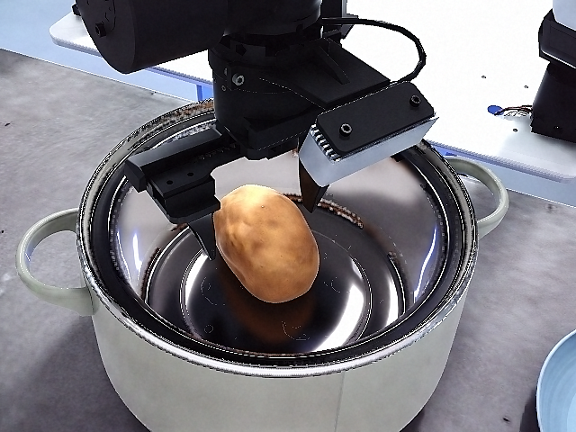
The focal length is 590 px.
| Euclidean the potato @ (262, 220)–the surface at (549, 407) (cm) | 23.4 |
| Euclidean the surface at (58, 343)–the surface at (418, 136) (cm) | 30.4 |
| Euclidean the surface at (15, 286)–the surface at (406, 279) (cm) | 30.6 |
| Euclidean the surface at (173, 260)–the surface at (392, 276) (cm) | 16.2 |
| the surface at (392, 276) distance from lens (cm) | 43.1 |
| the potato @ (262, 220) distance from lens (cm) | 38.4 |
